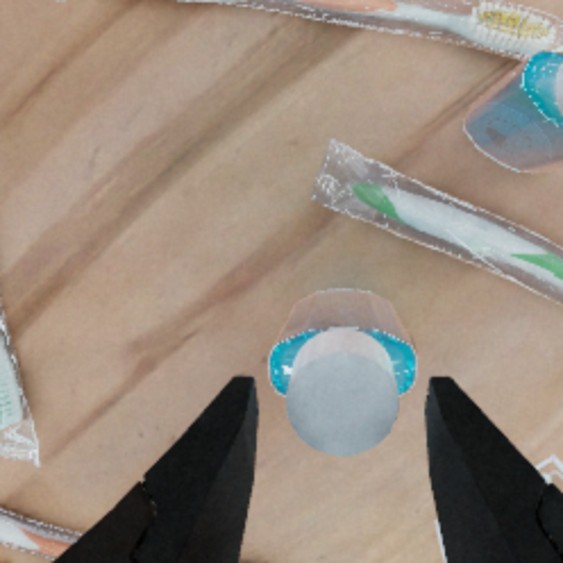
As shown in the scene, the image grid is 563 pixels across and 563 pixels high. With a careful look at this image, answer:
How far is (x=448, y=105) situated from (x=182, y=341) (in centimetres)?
13.1

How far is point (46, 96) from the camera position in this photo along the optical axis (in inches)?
7.39

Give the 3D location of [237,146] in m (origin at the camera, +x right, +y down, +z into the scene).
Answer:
(-0.016, -0.048, 0.181)

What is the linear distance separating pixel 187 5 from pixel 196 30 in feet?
0.039

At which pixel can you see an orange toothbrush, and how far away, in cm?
(44,539), 20.1 cm

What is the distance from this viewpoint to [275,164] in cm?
18.0

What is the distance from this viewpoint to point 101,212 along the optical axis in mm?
190

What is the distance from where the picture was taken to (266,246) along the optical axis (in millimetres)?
184

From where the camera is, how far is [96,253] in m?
0.193

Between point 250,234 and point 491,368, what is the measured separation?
102 mm

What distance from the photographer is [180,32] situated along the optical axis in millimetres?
178

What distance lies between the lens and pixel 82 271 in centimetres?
19.4

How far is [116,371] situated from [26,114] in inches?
4.38

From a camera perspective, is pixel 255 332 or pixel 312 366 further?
pixel 255 332

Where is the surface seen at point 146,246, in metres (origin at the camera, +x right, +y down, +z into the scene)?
(-0.051, -0.013, 0.190)

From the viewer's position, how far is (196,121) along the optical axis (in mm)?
182

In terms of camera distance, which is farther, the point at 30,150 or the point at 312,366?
the point at 30,150

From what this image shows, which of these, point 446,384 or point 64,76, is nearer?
point 446,384

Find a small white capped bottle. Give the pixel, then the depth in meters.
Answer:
(539, 144), 0.126 meters
